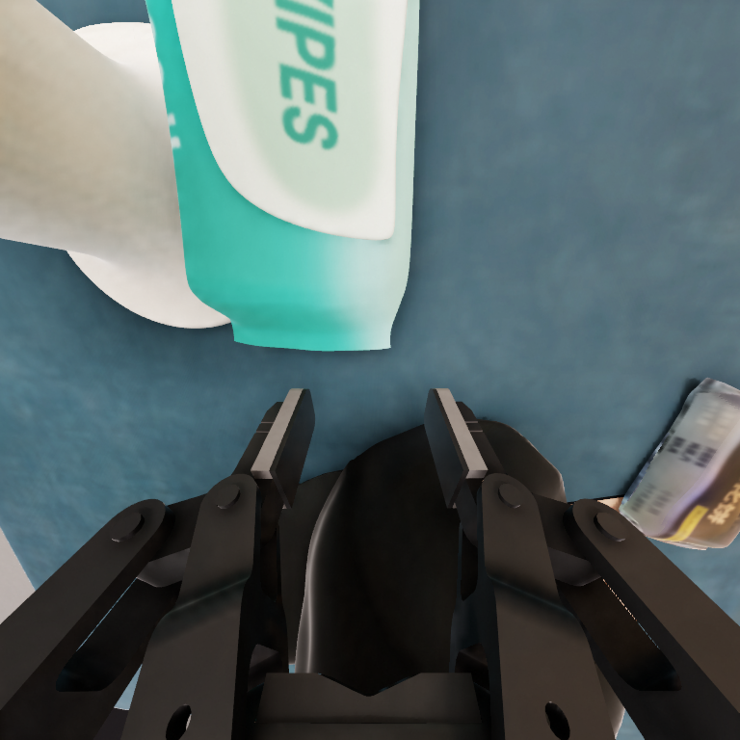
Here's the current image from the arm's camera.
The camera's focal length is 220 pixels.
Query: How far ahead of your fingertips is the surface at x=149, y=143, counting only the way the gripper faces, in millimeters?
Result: 48 millimeters
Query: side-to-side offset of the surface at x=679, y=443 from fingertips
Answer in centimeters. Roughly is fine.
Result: right: 20 centimeters
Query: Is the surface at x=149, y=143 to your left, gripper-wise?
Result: yes
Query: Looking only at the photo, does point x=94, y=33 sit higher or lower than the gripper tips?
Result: higher
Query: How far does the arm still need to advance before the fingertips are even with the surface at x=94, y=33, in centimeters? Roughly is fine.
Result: 11 centimeters
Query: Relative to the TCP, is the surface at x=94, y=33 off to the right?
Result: no
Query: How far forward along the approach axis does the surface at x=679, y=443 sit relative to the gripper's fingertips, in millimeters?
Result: 24 millimeters
